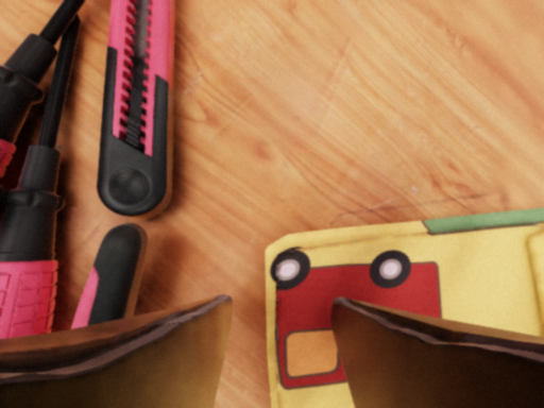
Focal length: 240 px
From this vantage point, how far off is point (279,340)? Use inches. Approx. 3.9 in
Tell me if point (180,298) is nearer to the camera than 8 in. Yep
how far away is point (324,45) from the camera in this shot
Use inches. Approx. 5.0 in
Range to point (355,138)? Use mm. Approx. 123 mm
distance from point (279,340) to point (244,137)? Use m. Approx. 0.092 m
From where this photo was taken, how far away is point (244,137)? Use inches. Approx. 4.5 in
